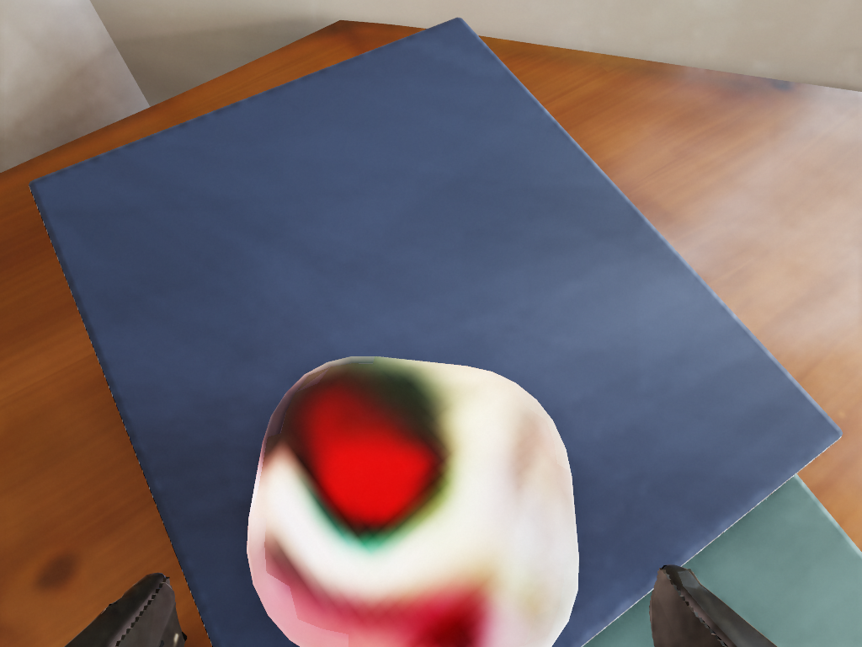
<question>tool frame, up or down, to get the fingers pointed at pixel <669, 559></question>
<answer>Down.</answer>
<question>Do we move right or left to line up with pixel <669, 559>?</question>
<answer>Right.</answer>
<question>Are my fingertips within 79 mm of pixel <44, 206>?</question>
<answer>No.</answer>
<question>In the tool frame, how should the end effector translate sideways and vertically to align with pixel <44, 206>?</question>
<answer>Left 11.6 cm, up 4.6 cm.</answer>
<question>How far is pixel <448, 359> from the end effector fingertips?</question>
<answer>6.7 cm.</answer>
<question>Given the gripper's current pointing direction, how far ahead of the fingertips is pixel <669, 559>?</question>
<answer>2.5 cm.</answer>
